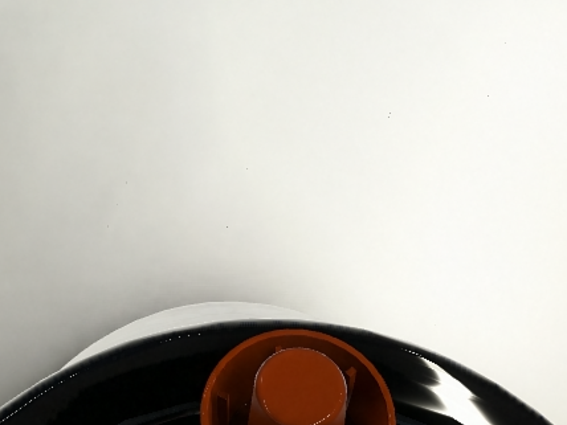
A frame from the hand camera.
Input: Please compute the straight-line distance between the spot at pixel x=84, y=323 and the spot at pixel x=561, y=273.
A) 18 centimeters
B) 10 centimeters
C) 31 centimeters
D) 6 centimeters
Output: B
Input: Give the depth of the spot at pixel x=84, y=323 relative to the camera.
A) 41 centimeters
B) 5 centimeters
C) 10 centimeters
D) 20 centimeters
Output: D
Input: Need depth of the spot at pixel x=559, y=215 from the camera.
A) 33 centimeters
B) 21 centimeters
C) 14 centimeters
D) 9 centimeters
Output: B
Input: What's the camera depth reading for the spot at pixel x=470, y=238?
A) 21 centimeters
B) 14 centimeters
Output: A
